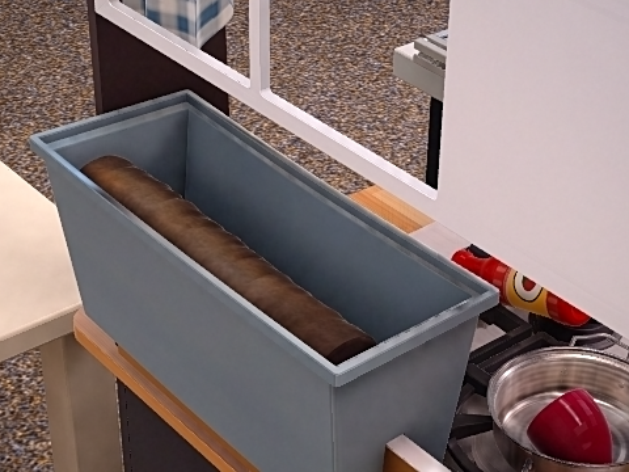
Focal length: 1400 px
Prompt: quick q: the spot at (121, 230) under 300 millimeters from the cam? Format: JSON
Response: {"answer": false}

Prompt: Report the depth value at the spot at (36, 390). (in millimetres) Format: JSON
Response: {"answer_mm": 1667}

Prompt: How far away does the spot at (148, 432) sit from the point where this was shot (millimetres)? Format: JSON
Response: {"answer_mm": 874}

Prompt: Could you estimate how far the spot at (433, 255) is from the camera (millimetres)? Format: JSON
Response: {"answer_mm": 664}

